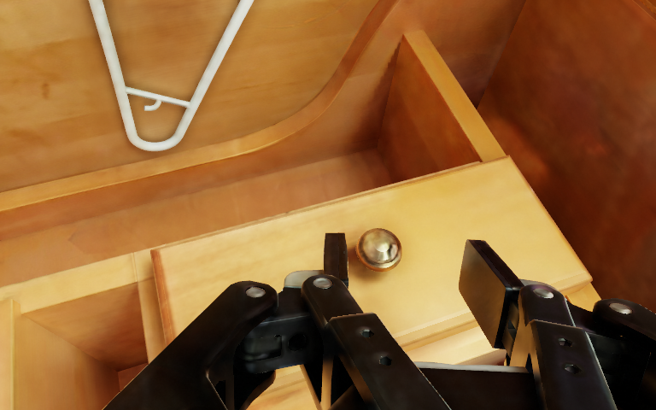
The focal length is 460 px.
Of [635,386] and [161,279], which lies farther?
[161,279]

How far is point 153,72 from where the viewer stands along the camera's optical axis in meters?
0.32

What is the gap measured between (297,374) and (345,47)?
26.0 cm

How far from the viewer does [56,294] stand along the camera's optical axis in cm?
22.9

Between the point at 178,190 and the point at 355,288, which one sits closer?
the point at 355,288

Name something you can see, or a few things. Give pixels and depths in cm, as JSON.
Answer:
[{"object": "white clothes hanger", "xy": [115, 73], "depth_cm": 30.7}]

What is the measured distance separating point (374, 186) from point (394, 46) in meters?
0.13

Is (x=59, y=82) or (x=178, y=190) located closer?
(x=59, y=82)

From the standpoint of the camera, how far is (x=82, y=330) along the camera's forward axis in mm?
261

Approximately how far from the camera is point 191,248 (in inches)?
8.84

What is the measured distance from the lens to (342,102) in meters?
0.39

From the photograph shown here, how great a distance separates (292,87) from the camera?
0.38 metres

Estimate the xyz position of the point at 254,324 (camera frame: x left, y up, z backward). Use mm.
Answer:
(18, -29, -110)

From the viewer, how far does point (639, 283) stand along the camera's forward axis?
1.079 ft

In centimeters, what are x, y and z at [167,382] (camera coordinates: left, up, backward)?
(3.0, -3.3, -8.5)

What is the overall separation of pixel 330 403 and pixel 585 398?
51mm

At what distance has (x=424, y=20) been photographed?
0.34 metres

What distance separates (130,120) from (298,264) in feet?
0.67
